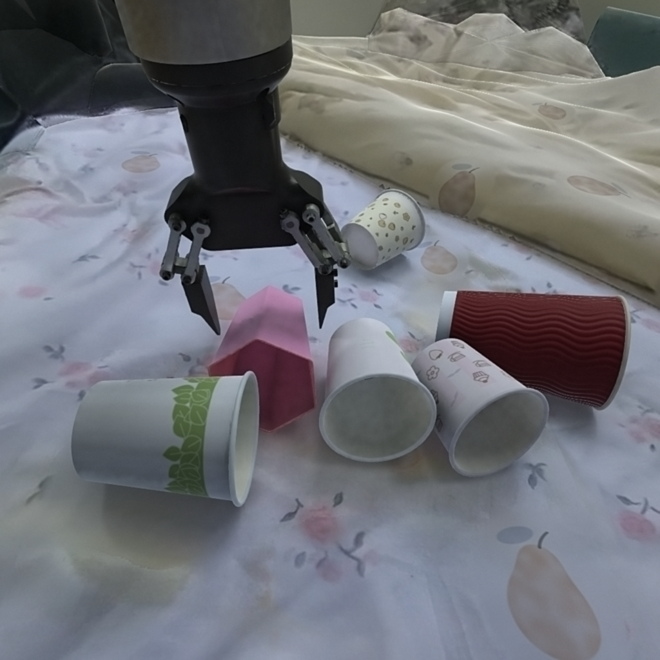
Does the white paper cup at x=144, y=446 measure wider than 30 mm across? Yes or no?

yes

Looking at this picture, how long is the white paper cup at x=144, y=446?

approx. 102 mm

Which has the larger depth value, the cream printed paper cup at x=374, y=245 or the white paper cup at x=144, y=446?

the cream printed paper cup

